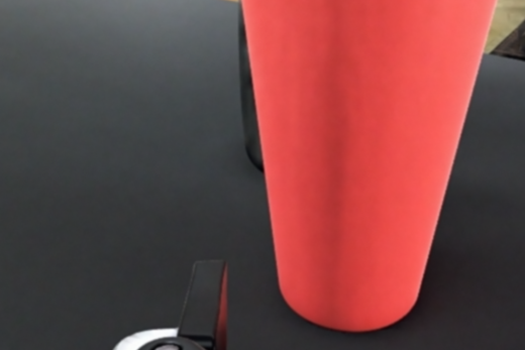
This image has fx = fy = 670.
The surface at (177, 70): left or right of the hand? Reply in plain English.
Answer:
Hmm, left.
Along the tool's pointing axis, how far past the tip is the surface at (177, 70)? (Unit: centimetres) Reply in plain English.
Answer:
34.5cm along the approach axis.
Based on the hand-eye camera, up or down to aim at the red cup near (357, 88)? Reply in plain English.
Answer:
It's up.
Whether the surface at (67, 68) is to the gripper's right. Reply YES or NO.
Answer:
NO.
